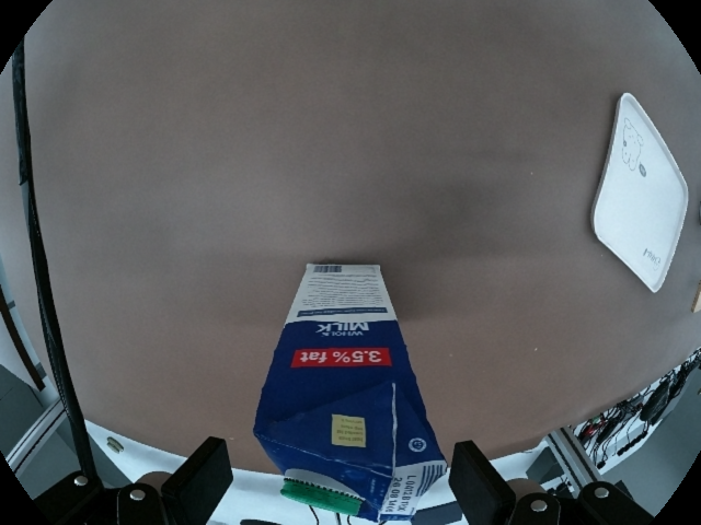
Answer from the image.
* **the white tray at x=643, y=199 depth estimate:** 9.1 in
* **point-to-point distance the white tray at x=643, y=199–the spot at x=257, y=131:** 20.5 in
* **nearer item, the spot at x=362, y=245 vs the spot at x=301, y=455:** the spot at x=301, y=455
* **the spot at x=584, y=290 farther than the spot at x=323, y=42 by:** 3.3 in
* **range the spot at x=301, y=455 to the spot at x=119, y=143:** 13.6 in
